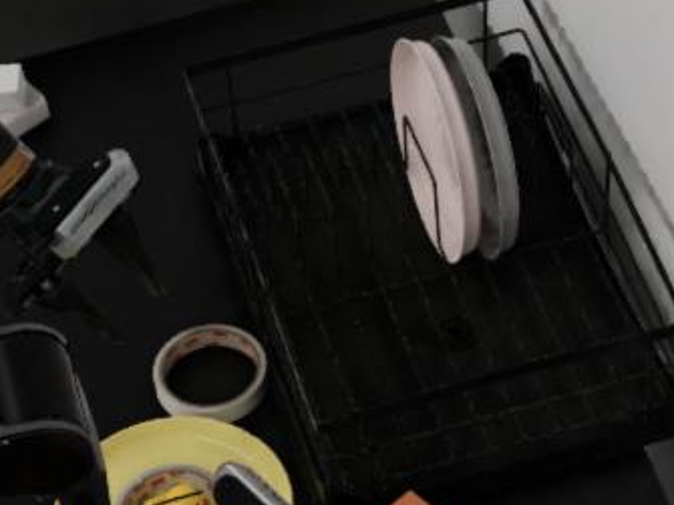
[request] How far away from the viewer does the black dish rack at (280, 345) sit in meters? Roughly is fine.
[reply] It's about 2.3 m away.
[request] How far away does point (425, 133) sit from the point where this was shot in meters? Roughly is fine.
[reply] Maybe 2.5 m.
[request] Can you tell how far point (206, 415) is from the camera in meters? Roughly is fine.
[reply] 2.4 m or so.
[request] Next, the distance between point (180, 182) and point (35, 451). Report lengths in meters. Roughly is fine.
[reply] Best guess: 0.8 m.
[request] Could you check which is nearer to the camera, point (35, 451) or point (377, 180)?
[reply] The closer one is point (35, 451).
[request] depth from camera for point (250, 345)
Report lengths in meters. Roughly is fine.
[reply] Approximately 2.4 m.
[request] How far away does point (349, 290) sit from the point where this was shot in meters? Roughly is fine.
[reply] Around 2.4 m.
